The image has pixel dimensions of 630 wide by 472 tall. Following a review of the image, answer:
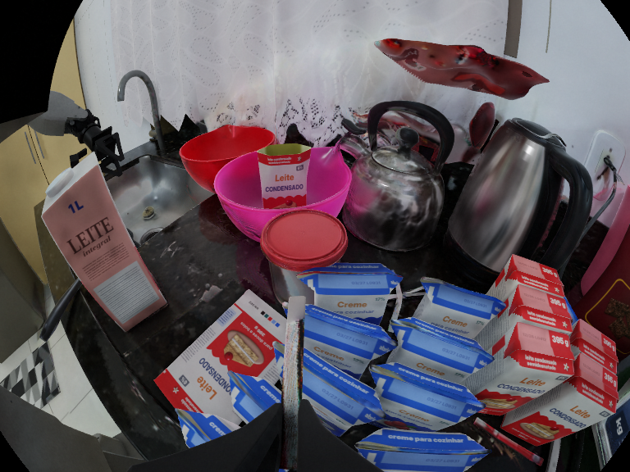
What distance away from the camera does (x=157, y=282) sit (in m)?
0.32

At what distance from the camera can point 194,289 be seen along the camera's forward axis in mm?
312

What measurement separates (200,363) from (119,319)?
123 mm

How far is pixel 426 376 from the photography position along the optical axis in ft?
0.51

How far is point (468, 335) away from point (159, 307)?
14.12 inches

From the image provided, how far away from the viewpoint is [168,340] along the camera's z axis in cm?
25.0

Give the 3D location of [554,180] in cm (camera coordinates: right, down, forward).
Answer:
(27.5, -6.3, 19.5)

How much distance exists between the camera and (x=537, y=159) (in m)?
0.20

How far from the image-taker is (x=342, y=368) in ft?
0.63

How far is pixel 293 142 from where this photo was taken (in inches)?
22.07

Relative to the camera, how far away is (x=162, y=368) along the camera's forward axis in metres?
0.22

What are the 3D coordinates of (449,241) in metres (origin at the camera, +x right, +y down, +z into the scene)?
(0.204, 0.008, 0.349)

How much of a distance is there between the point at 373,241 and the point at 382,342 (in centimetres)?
22.1

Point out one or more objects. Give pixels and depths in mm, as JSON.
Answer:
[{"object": "dark red wavy sheet", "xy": [493, 70], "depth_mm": 173}, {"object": "steel stovetop kettle", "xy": [394, 208], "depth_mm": 331}, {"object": "condensed milk carton", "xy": [531, 415], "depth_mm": 129}]

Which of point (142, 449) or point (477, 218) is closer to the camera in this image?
point (142, 449)

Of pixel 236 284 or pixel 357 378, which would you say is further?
pixel 236 284

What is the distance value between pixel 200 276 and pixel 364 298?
0.771ft

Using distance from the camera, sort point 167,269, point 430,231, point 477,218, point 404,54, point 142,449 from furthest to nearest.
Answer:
point 430,231
point 167,269
point 477,218
point 404,54
point 142,449
